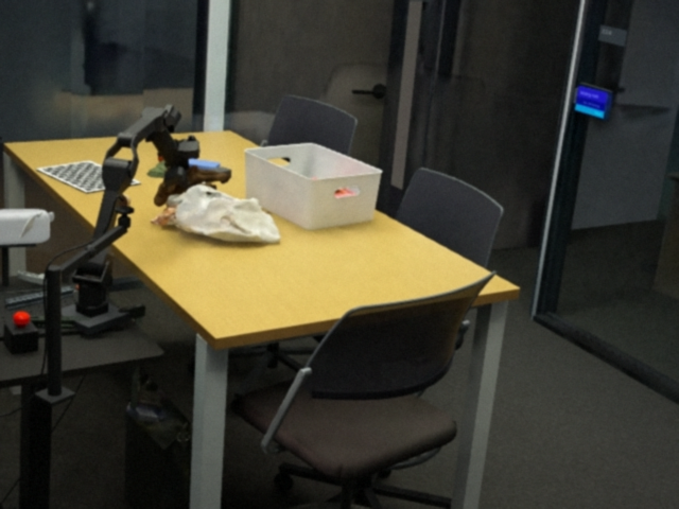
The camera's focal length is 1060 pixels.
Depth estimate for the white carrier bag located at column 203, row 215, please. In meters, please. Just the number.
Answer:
3.04
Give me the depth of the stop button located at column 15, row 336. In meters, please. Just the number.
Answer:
2.58
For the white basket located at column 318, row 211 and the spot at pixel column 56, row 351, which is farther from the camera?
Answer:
white basket located at column 318, row 211
